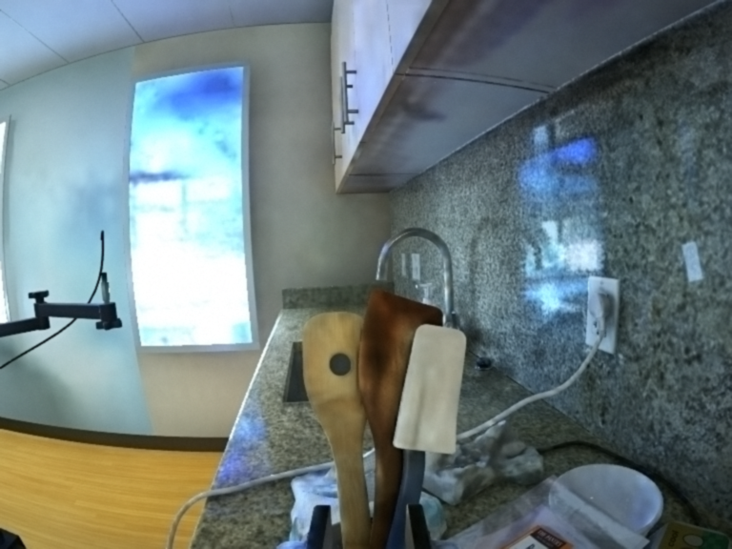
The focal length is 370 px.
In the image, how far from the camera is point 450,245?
1.152 metres

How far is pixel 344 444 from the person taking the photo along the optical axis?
254mm

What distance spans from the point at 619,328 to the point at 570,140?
0.318 m

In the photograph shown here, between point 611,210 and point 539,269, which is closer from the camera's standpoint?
point 611,210

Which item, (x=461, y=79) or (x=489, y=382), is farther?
(x=489, y=382)

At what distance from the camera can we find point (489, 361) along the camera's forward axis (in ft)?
2.854

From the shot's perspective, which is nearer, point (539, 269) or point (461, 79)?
point (461, 79)

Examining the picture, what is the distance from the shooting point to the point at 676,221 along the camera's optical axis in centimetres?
33.8

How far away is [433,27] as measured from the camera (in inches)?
14.91

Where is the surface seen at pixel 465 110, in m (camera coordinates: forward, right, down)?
(0.688, 0.205, -0.339)

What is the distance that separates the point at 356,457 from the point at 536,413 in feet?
1.645

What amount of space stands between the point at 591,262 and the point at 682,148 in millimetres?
247

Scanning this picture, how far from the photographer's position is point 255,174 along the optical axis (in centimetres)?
185.3

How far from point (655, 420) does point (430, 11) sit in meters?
0.593

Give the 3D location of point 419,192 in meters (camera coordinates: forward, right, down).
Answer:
(1.426, 0.214, -0.327)

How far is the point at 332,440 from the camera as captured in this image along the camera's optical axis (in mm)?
254

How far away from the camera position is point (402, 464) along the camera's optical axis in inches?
9.76
